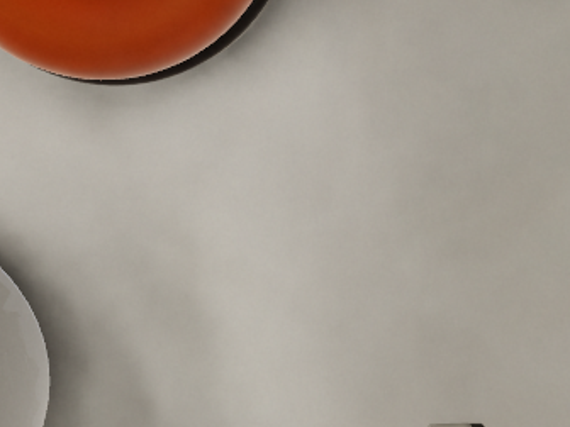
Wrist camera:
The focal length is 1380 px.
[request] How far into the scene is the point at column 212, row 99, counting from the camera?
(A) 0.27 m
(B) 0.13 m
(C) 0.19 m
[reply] A
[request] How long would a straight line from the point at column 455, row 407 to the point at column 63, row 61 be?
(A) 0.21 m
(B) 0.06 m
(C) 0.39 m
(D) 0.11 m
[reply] D
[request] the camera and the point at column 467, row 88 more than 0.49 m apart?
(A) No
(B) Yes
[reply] A
